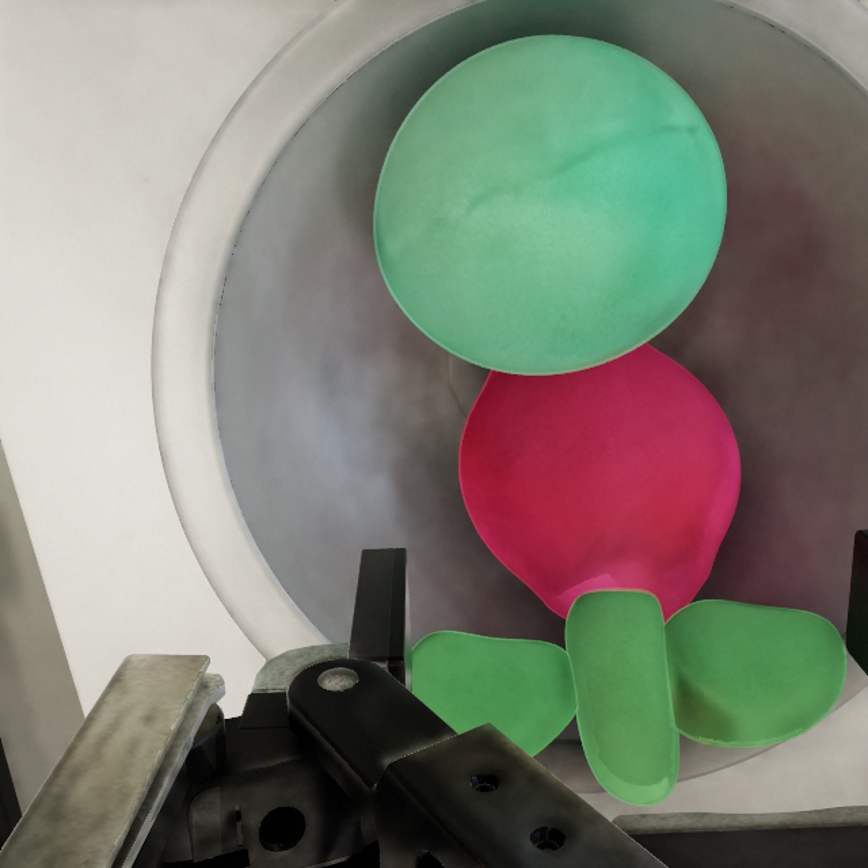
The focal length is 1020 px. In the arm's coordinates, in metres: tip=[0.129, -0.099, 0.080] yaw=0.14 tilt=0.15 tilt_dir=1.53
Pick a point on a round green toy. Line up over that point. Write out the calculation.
Round green toy: at (551, 168)
Where the gripper would land: (582, 530)
Gap right in the picture ≈ -0.009 m
Gap up in the picture ≈ 0.068 m
Picture right, in the arm's axes = (cos(yaw), sin(yaw)) = (cos(0.14), sin(0.14)) = (0.990, 0.140)
Picture up, in the arm's axes = (-sin(yaw), cos(yaw)) = (-0.140, 0.990)
Move = gap right × picture right + gap up × picture up = -0.009 × (0.990, 0.140) + 0.068 × (-0.140, 0.990) = (-0.018, 0.066) m
Goal = tip + move = (0.129, -0.099) + (-0.018, 0.066) = (0.111, -0.033) m
Distance to move = √((-0.018)² + 0.066²) = 0.068 m
Lined up before moving (within 0.02 m)? 0.068 ≥ 0.02, so no
